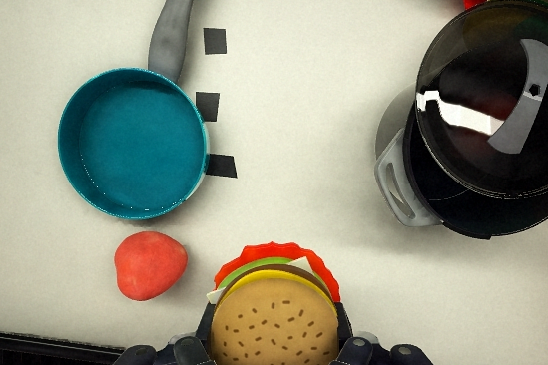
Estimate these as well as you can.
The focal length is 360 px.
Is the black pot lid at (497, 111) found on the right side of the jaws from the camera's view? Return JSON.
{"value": true}
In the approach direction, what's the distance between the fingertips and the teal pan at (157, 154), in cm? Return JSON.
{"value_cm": 11.0}
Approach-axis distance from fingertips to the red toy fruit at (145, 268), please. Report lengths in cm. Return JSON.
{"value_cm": 5.3}
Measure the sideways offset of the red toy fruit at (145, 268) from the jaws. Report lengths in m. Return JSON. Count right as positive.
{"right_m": -0.095}
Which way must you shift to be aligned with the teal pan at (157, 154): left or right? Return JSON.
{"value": "left"}
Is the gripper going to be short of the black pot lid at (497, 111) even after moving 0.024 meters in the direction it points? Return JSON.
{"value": false}
